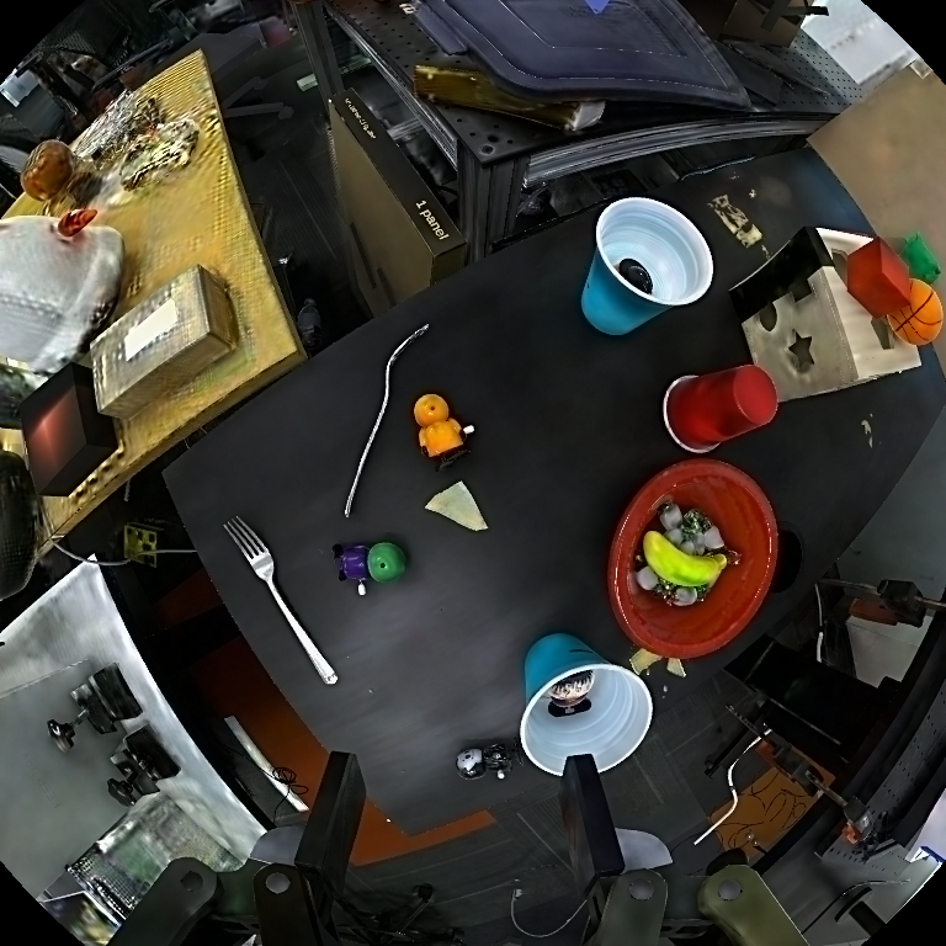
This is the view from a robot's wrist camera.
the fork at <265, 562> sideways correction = left by 0.19 m
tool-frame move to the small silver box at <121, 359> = left by 0.34 m, up by 0.14 m, forward by 0.24 m
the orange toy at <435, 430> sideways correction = left by 0.03 m
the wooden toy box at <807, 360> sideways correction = right by 0.33 m
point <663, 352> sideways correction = right by 0.19 m
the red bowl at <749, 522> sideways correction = right by 0.26 m
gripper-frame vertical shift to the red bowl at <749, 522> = down by 0.02 m
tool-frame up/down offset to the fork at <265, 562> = down by 0.06 m
